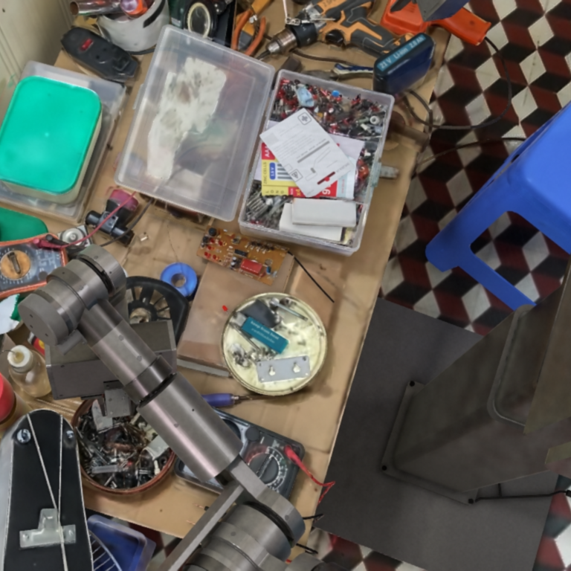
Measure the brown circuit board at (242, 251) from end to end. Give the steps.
Physical size ≈ 11.9 cm
Edges: (203, 235), (280, 267)
Apparent size = √((280 - 203)² + (267 - 235)²) = 83 px
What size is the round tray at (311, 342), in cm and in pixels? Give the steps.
Physical size ≈ 14.7 cm
Edges: (237, 307), (311, 381)
Apparent size = √((311 - 237)² + (381 - 307)²) = 105 px
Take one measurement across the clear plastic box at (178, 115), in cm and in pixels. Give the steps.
Physical size ≈ 17.2 cm
Edges: (134, 101), (254, 141)
Apparent size = √((254 - 134)² + (141 - 101)²) = 126 px
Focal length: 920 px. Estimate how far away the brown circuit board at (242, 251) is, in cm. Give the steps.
Distance from the camera = focal length × physical size / apparent size = 920 × 11.9 / 83 = 131.9 cm
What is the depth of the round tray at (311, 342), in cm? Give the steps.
Distance from the camera = focal length × physical size / apparent size = 920 × 14.7 / 105 = 128.8 cm
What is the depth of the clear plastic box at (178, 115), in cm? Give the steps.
Distance from the camera = focal length × physical size / apparent size = 920 × 17.2 / 126 = 125.6 cm
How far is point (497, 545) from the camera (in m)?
1.778
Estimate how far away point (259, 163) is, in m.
1.258
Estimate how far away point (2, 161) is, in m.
1.285
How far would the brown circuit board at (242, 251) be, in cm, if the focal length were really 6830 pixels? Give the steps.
Distance from the camera = focal length × physical size / apparent size = 6830 × 11.9 / 83 = 979.2 cm
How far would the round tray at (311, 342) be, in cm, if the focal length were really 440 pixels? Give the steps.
Distance from the camera = focal length × physical size / apparent size = 440 × 14.7 / 105 = 61.6 cm
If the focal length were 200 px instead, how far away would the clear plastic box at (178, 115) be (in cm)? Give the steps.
Distance from the camera = focal length × physical size / apparent size = 200 × 17.2 / 126 = 27.3 cm
